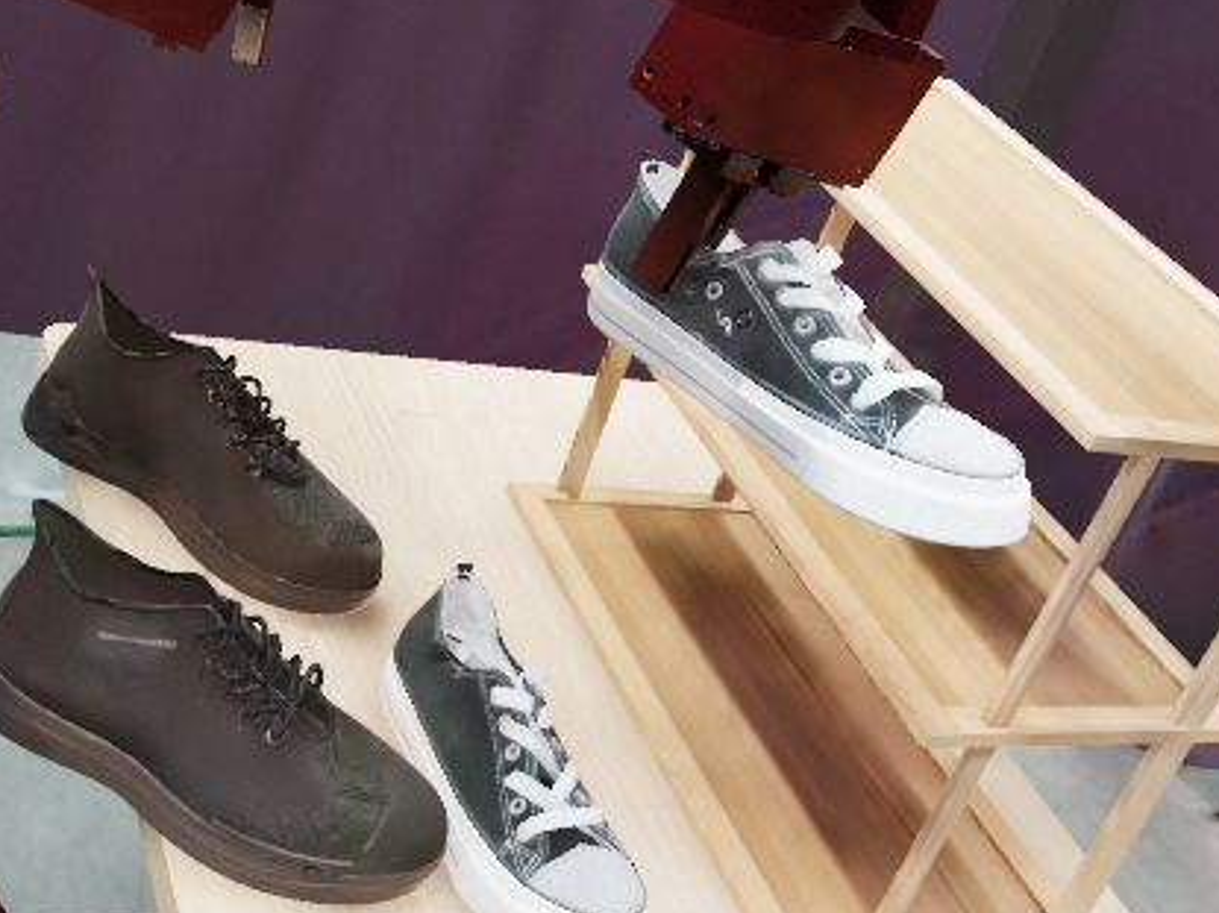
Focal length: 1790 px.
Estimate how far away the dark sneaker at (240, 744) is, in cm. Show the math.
Physical span ~ 26.7 cm
Edge pixels: (3, 591), (434, 870)
Span in the image = sqrt((434 - 3)**2 + (870 - 591)**2) = 513 px
Distance = focal length * physical span / span in the image = 1790 * 26.7 / 513 = 93.2 cm
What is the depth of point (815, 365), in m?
0.78
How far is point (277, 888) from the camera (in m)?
0.90
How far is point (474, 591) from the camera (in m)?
1.07
